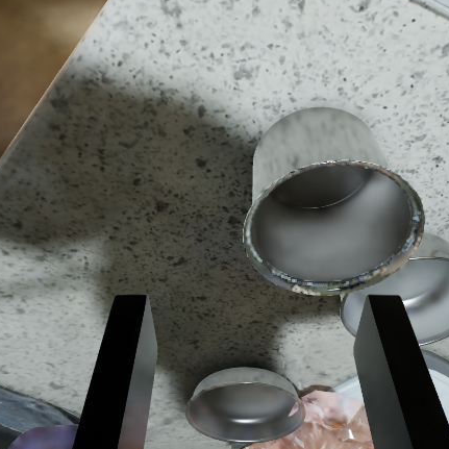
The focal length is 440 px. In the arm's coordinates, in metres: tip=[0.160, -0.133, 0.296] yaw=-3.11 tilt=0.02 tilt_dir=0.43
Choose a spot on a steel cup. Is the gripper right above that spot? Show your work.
Steel cup: pixel (301, 230)
Where the gripper would land: (248, 36)
Offset right in the picture ≈ 0.042 m
Offset up in the picture ≈ -0.133 m
Picture right, in the arm's axes = (cos(yaw), sin(yaw)) = (cos(-3.11), sin(-3.11)) = (-1.000, -0.032)
Picture up, in the arm's axes = (-sin(yaw), cos(yaw)) = (0.032, -1.000)
Move = offset right × picture right + offset up × picture up = 0.042 × (-1.000, -0.032) + (-0.133) × (0.032, -1.000) = (-0.046, 0.132) m
New position = tip + move = (0.160, -0.133) + (-0.046, 0.132) = (0.114, -0.001) m
Length of the move = √((-0.046)² + 0.132²) = 0.140 m
Lined up (within 0.02 m)? 0.140 ≥ 0.02, so no
